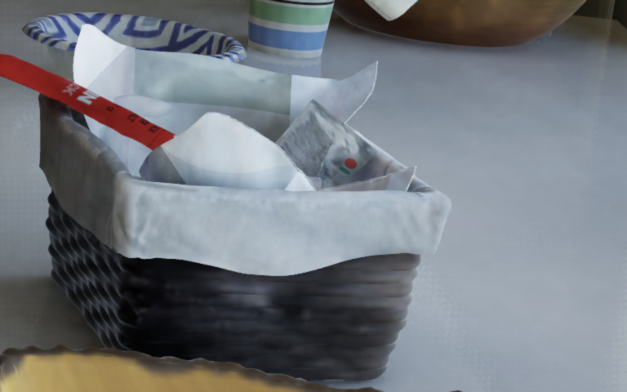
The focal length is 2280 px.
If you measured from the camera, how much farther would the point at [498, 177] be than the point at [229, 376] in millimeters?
619 millimeters.
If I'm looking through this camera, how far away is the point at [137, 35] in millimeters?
1622 millimeters.
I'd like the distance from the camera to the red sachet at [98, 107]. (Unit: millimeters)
1055 millimeters.
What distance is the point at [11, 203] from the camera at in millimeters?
1232 millimeters.
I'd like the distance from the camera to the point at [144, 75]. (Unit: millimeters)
1112 millimeters.
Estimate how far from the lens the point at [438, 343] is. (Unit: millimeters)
1079 millimeters.
